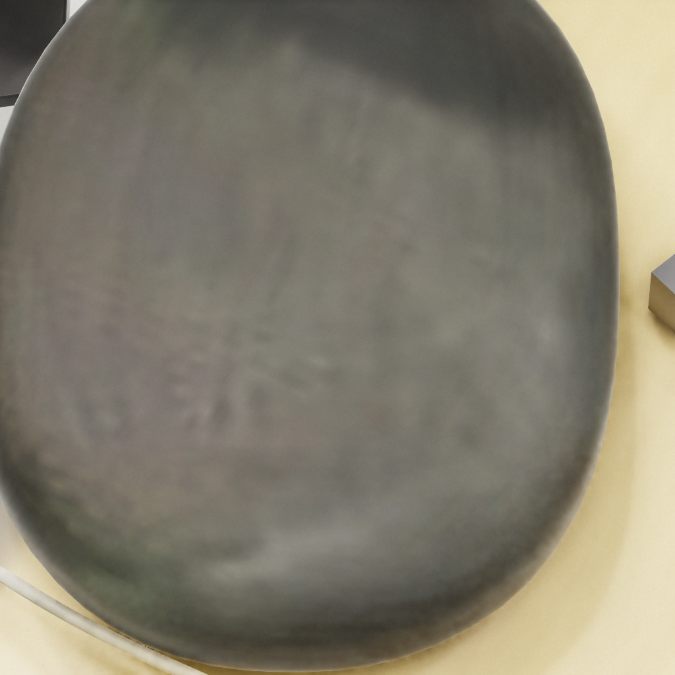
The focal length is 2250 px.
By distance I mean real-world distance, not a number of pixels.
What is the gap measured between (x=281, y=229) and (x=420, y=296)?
0.04 metres

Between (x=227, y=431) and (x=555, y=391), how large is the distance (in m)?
0.08

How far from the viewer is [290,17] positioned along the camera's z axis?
1.908 ft

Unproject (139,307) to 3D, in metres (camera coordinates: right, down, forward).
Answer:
(-0.048, -0.007, 0.547)

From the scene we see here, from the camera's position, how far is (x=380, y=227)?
0.55 meters

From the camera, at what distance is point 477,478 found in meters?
0.53

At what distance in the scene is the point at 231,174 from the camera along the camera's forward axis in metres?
0.56

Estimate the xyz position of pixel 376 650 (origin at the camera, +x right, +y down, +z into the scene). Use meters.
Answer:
(0.009, 0.075, 0.541)

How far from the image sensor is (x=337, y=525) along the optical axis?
0.52 meters

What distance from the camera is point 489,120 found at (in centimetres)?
56.5

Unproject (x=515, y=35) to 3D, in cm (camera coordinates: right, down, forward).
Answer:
(4.6, -7.8, 58.1)

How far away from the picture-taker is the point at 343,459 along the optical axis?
52.7 cm

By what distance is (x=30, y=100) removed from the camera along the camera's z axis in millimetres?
587

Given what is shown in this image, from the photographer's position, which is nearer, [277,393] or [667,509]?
[277,393]

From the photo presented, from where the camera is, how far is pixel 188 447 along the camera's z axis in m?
0.53

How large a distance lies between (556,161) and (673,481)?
93 mm

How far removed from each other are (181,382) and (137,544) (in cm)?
4.0

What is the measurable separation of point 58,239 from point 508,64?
0.403ft

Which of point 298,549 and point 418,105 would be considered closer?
point 298,549
